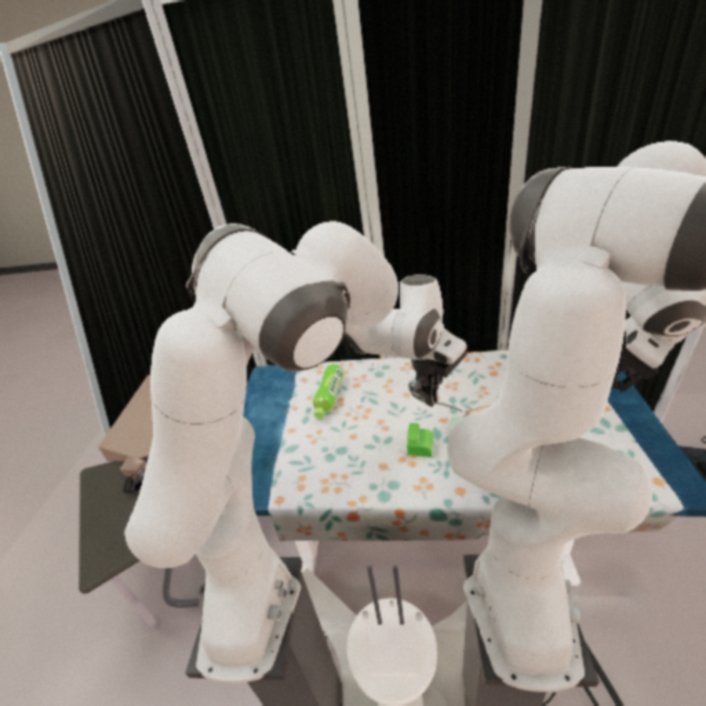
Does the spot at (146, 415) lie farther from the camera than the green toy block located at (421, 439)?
yes
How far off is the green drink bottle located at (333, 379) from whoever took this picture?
~127.7 cm
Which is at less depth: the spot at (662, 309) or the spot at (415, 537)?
the spot at (662, 309)
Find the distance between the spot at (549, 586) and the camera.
~64.8 cm
